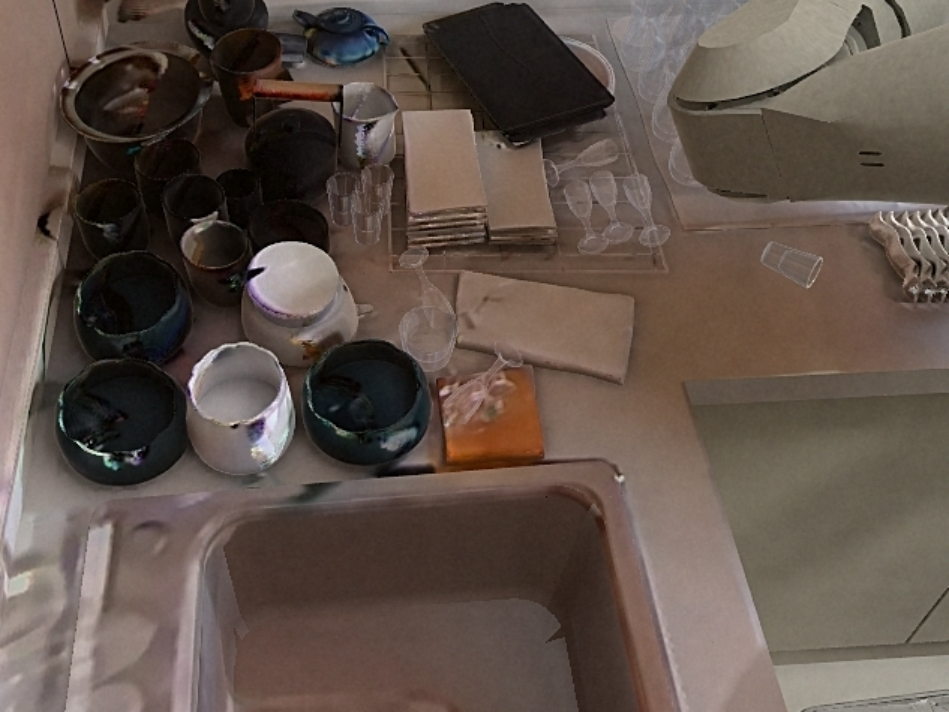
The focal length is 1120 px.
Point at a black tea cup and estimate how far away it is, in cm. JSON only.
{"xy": [116, 225], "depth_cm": 108.5}
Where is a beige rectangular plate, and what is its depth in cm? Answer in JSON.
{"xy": [441, 167], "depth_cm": 115.3}
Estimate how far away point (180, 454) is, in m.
0.963
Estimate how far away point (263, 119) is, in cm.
118.6
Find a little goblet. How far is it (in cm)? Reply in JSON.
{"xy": [464, 399], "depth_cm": 97.2}
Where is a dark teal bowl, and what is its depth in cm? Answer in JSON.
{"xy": [377, 412], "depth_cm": 99.7}
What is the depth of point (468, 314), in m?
1.066
